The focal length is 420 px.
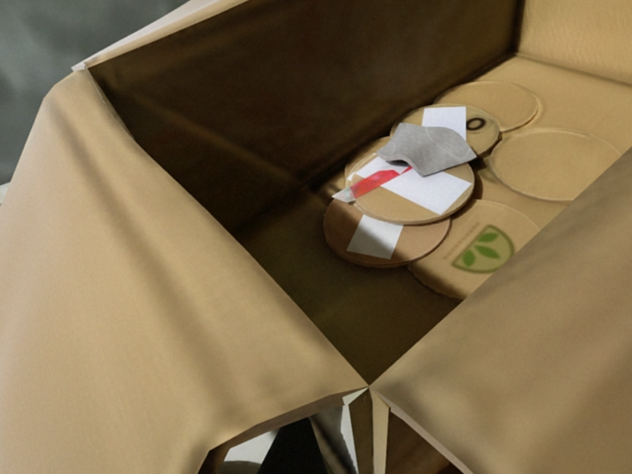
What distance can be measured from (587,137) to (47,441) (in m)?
0.23

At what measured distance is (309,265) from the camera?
0.18 m

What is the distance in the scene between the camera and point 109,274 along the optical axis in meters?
0.06

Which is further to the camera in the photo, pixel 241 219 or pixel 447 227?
pixel 241 219

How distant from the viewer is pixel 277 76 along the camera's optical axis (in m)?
0.17

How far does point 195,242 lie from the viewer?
0.198 ft

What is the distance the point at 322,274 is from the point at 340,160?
78 millimetres

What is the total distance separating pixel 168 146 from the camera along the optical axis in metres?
0.16

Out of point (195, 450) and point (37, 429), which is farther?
point (37, 429)

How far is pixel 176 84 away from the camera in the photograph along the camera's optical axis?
147mm

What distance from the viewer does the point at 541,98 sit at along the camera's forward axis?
23.5 centimetres

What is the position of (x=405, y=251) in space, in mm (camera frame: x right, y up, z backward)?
(36, -6, -169)

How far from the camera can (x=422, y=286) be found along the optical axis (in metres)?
0.16

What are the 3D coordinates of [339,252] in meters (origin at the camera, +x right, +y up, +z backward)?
(0.010, -0.007, -0.176)

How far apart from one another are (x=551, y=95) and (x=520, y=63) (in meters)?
0.04
